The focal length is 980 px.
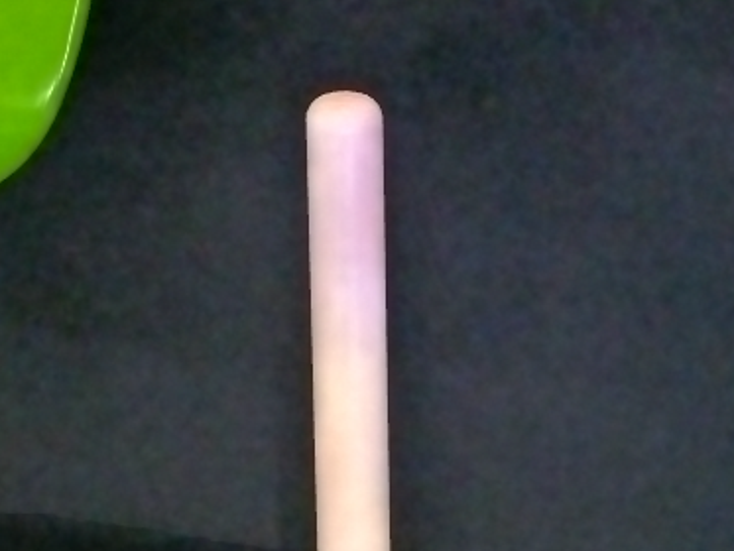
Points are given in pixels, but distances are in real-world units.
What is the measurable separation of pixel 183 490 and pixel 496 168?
0.060m

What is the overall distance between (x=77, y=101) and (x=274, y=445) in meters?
0.050

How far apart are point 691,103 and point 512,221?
24 mm

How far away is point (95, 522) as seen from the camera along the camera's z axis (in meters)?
0.136

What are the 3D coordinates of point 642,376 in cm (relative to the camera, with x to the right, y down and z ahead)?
(3.5, 1.3, 12.3)

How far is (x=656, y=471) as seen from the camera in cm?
12.9

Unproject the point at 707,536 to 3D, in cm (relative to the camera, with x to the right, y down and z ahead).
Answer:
(4.6, 3.5, 13.3)

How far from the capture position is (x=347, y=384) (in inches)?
3.89

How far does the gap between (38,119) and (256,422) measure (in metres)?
0.059

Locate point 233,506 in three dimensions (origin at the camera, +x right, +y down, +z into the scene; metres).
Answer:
(-0.018, 0.031, 0.134)

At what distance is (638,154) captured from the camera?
0.111 metres

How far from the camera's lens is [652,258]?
0.381 feet

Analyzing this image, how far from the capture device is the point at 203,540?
136 mm

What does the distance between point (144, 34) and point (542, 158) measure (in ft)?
0.152

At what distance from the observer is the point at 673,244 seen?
0.115 meters

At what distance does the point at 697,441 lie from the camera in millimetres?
127

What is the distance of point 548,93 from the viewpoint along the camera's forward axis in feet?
0.355

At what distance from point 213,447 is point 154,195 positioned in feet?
0.115
